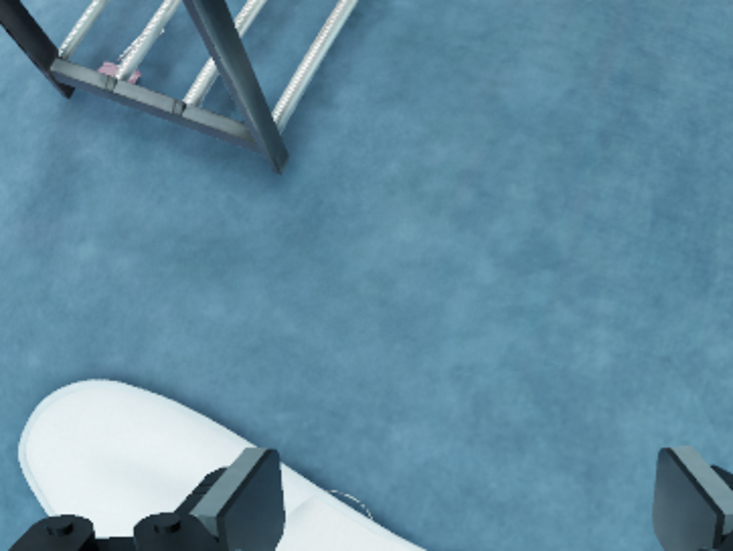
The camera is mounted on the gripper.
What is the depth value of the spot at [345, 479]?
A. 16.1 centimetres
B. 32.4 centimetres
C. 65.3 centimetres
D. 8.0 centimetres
B
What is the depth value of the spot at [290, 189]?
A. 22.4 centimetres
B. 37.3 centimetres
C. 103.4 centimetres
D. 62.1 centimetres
B
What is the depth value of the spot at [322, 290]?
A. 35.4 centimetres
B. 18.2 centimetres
A
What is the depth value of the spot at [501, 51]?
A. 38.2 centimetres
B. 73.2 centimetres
A
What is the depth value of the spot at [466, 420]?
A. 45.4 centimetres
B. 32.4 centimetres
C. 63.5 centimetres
B
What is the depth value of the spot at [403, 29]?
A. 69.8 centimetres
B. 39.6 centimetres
B
